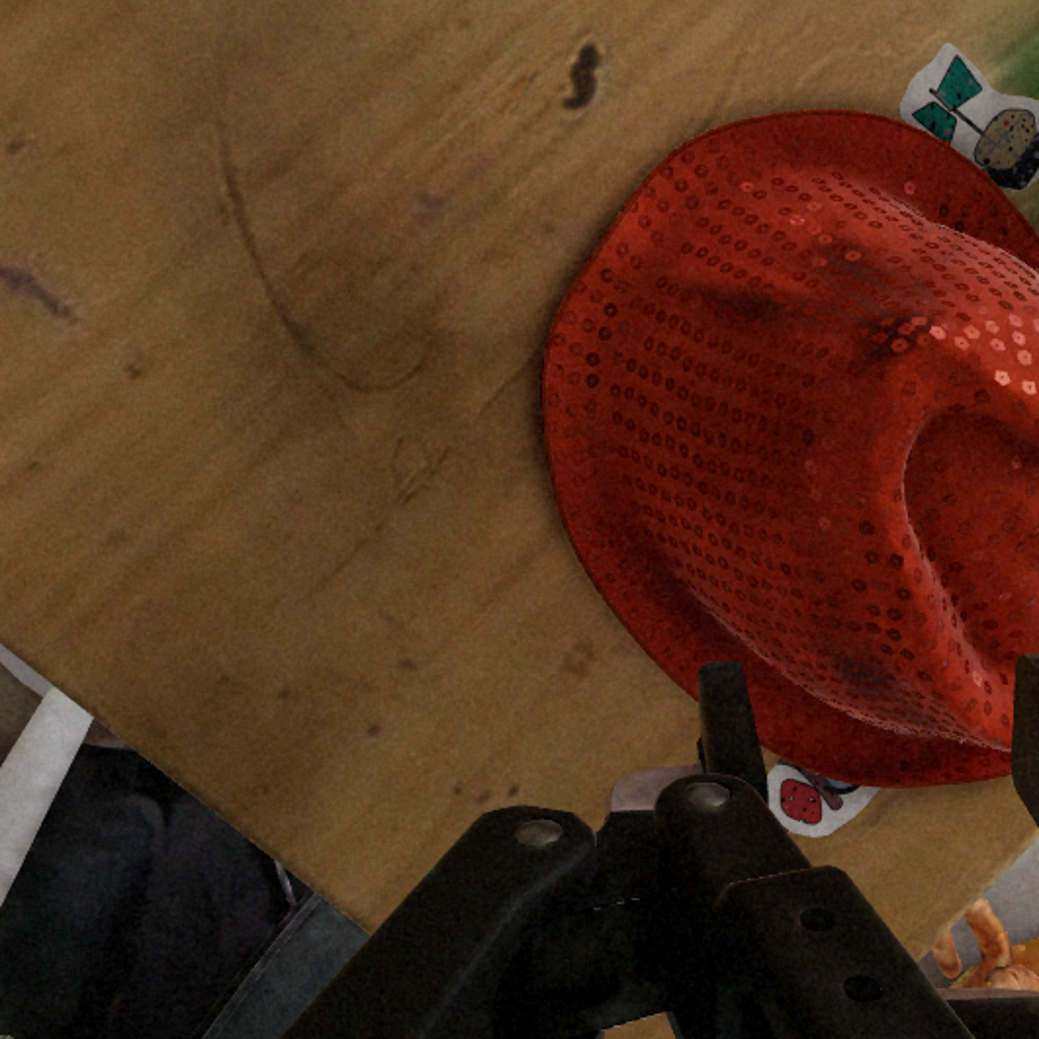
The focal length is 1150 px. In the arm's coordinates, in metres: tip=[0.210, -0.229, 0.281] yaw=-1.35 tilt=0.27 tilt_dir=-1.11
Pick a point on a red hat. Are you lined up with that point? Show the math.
Red hat: at (993, 462)
Spot straight below the gripper: (578, 476)
Gap right in the image ≈ 0.101 m
Gap up in the image ≈ 0.011 m
Image right, in the arm's axes = (cos(yaw), sin(yaw)) = (cos(-1.35), sin(-1.35)) = (0.219, -0.976)
Image up, in the arm's axes = (-sin(yaw), cos(yaw)) = (0.976, 0.219)
Move = gap right · image right + gap up · image up = 0.101 · (0.219, -0.976) + 0.011 · (0.976, 0.219) = (0.033, -0.096) m
New position = tip + move = (0.210, -0.229) + (0.033, -0.096) = (0.243, -0.325) m
Distance to move = √(0.033² + (-0.096)²) = 0.102 m
Lined up (within 0.02 m)? 0.102 ≥ 0.02, so no
